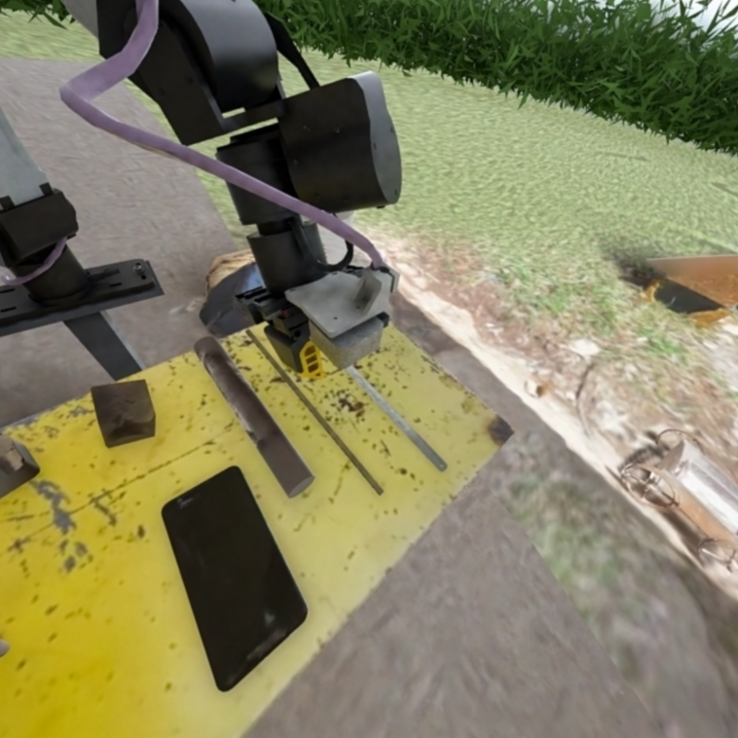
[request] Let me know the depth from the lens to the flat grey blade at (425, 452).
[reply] 367 mm.
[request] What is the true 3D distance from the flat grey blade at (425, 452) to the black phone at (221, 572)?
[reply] 220 mm.
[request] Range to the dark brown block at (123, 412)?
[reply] 326 mm.
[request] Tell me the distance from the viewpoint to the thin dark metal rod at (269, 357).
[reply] 420 mm.
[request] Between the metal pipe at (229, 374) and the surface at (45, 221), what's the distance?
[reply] 259 mm.
